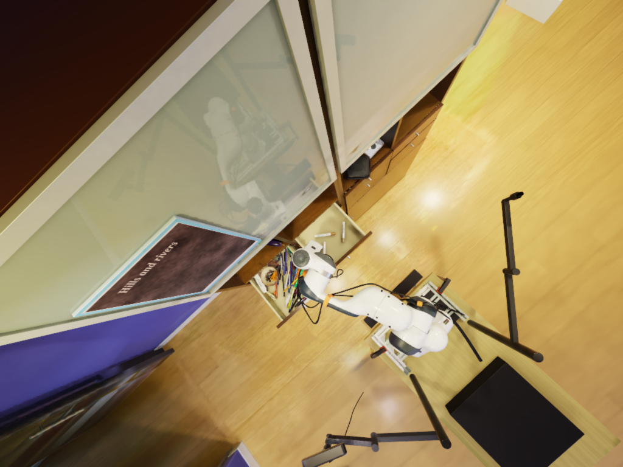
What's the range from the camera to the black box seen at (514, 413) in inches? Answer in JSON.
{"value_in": 52.3}
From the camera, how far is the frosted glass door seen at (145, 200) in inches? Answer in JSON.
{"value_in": 16.0}
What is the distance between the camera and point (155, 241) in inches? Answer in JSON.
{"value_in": 19.3}
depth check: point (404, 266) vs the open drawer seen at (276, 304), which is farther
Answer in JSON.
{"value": "point (404, 266)"}
